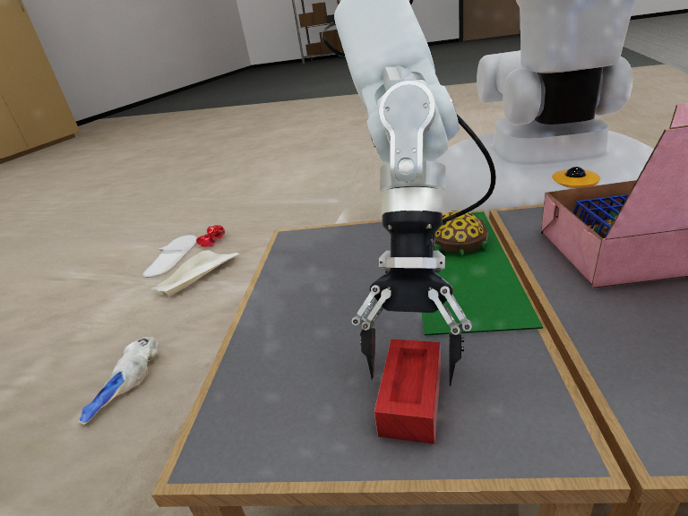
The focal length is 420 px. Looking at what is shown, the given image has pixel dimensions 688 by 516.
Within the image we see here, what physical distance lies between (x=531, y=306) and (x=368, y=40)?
42.6 centimetres

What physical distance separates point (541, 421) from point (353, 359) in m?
0.237

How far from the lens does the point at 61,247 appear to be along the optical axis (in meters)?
1.688

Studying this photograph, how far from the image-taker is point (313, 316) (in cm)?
67.5

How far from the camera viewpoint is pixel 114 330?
114.3cm

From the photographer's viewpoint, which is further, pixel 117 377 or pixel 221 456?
pixel 117 377

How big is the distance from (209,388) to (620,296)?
0.595 meters

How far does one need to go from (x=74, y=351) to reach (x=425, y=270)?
3.335 feet

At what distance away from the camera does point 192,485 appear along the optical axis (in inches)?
17.70

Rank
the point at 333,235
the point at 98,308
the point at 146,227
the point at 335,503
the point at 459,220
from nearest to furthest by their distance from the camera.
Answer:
the point at 335,503
the point at 459,220
the point at 333,235
the point at 98,308
the point at 146,227

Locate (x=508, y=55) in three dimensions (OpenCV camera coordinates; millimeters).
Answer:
(475, -587, 1228)

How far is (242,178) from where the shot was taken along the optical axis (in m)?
2.139

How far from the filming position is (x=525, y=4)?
0.890 meters

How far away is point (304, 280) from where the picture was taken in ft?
2.529

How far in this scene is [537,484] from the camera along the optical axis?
40.2cm

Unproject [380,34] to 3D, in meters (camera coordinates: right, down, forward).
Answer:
(0.044, -0.269, 0.512)

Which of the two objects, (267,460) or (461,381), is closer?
(267,460)
